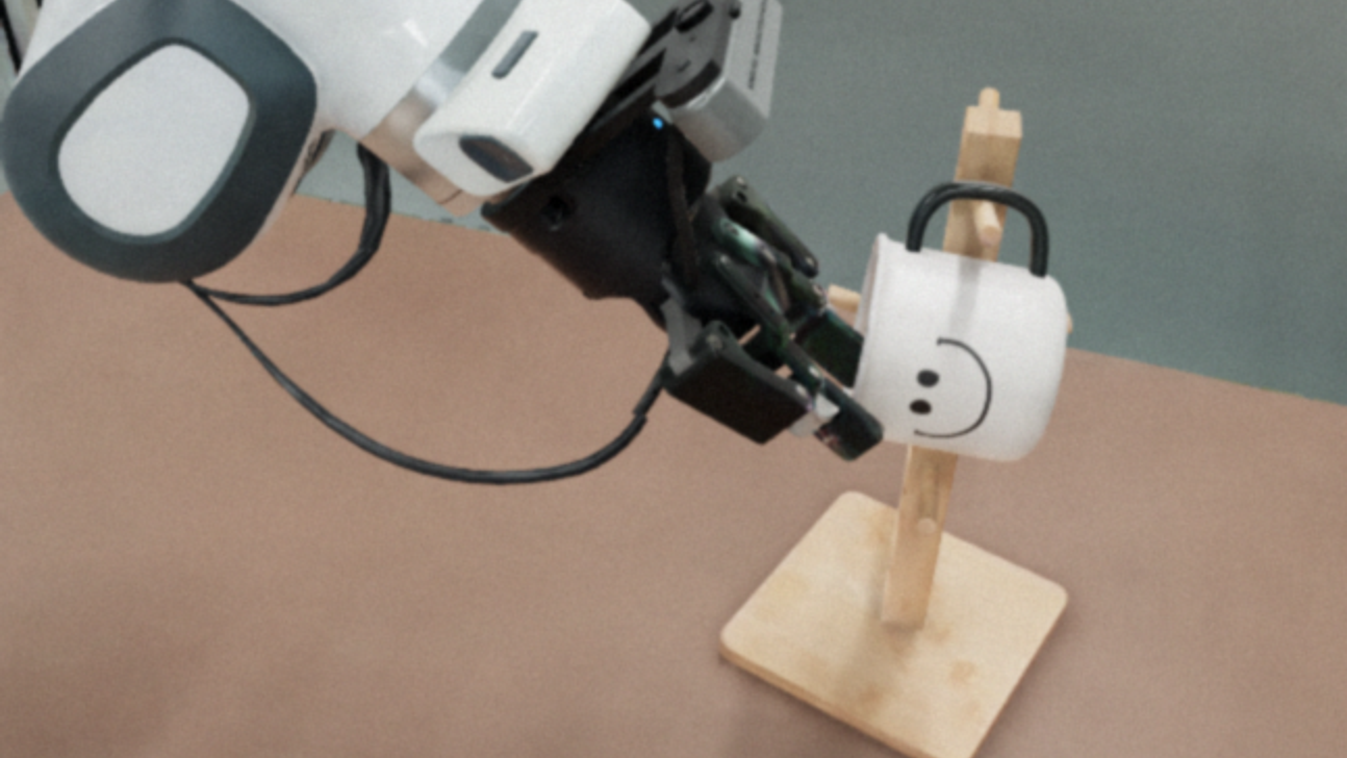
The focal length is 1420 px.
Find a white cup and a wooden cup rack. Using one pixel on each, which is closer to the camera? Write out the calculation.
White cup: pixel (937, 367), depth: about 61.1 cm
Wooden cup rack: pixel (946, 644), depth: about 83.0 cm
Compare the depths: 61.1 < 83.0
Answer: white cup
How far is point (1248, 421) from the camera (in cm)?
104.1
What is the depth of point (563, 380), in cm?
101.3
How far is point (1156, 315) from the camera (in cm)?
247.1
